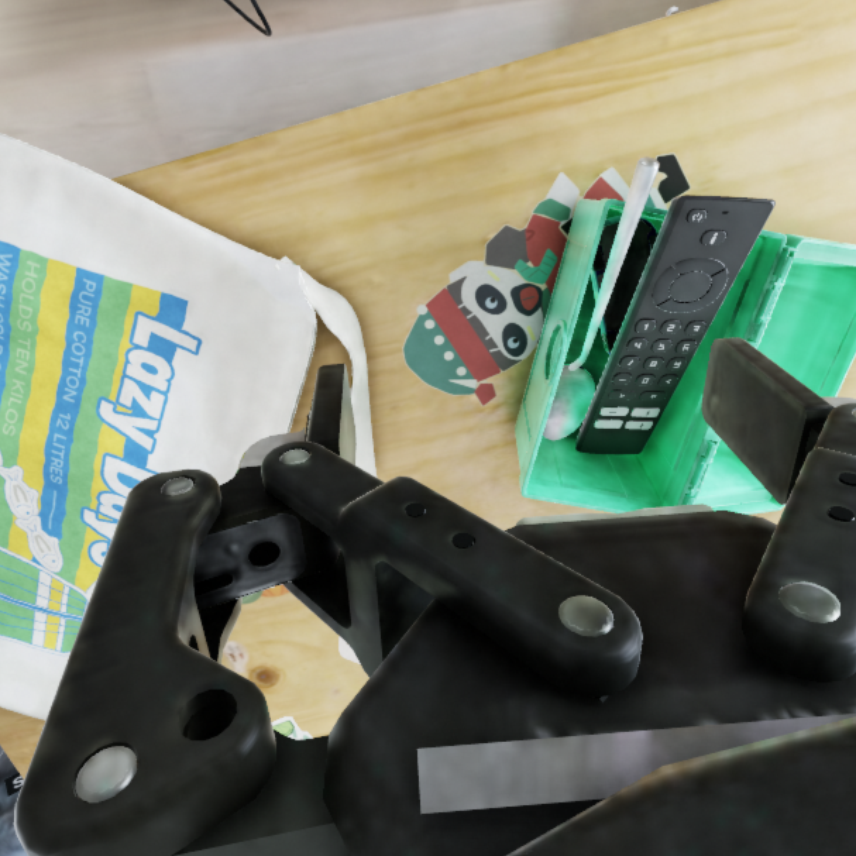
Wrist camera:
distance from fingertips to the teaspoon near (x=569, y=392)? I need it in inches. Number only.
Answer: 7.4
distance from fingertips to the black remote near (x=649, y=334)? I need it in inches. Number only.
Answer: 5.6
distance from fingertips to the spot at (x=193, y=334)? I need it in inches. Number only.
Answer: 8.8
